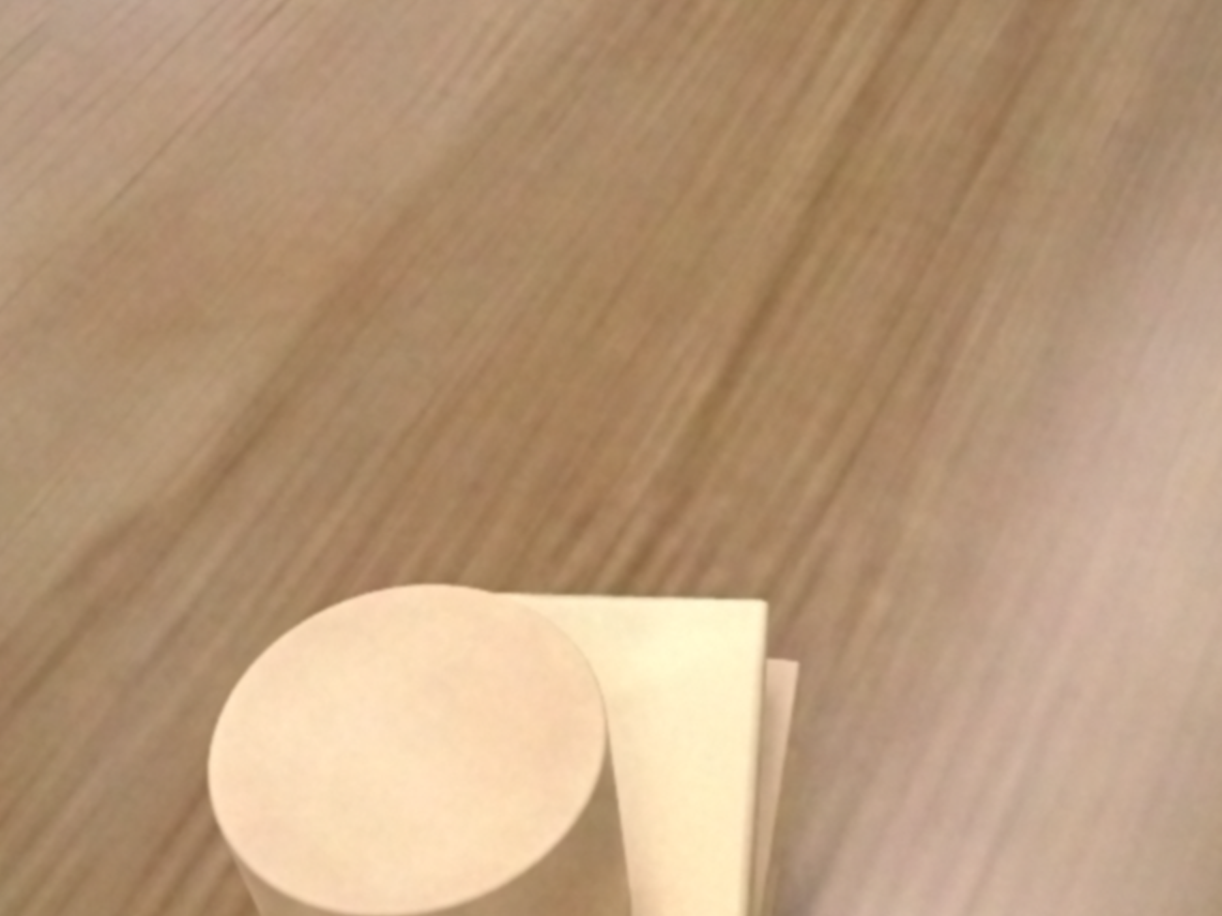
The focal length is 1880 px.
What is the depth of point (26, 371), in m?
0.286
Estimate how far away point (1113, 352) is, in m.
0.278
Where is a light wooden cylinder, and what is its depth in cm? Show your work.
Pixel: (454, 718)
Endpoints: (261, 915), (611, 748)
Span in the image = sqrt((611 - 261)^2 + (915 - 748)^2) = 388 px
Actual span: about 2.8 cm
Depth = focal length * actual span / span in the image = 1880 * 2.8 / 388 = 13.6 cm
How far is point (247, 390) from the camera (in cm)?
28.2
